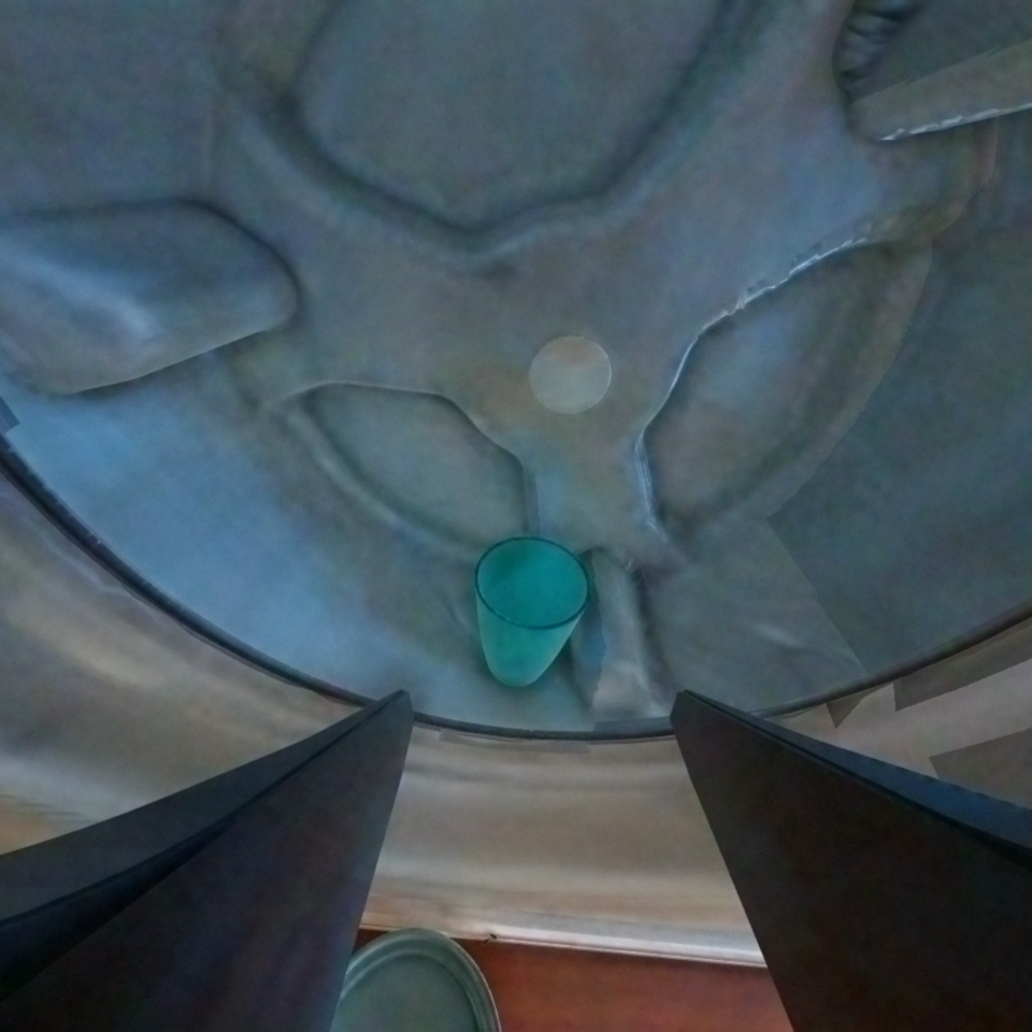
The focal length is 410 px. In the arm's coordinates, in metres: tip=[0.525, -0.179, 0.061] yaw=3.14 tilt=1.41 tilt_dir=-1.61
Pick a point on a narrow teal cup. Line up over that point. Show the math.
Narrow teal cup: at (516, 603)
Where the gripper would land: (486, 794)
Gap right in the image ≈ 0.003 m
Gap up in the image ≈ 0.059 m
Image right, in the arm's axes = (cos(yaw), sin(yaw)) = (cos(3.14), sin(3.14)) = (-1.000, 0.002)
Image up, in the arm's axes = (-sin(yaw), cos(yaw)) = (-0.002, -1.000)
Move = gap right × image right + gap up × image up = 0.003 × (-1.000, 0.002) + 0.059 × (-0.002, -1.000) = (-0.003, -0.059) m
Target = tip + move = (0.525, -0.179) + (-0.003, -0.059) = (0.522, -0.238) m
Distance to move = √((-0.003)² + (-0.059)²) = 0.059 m
Lined up before moving (within 0.02 m)? 0.059 ≥ 0.02, so no
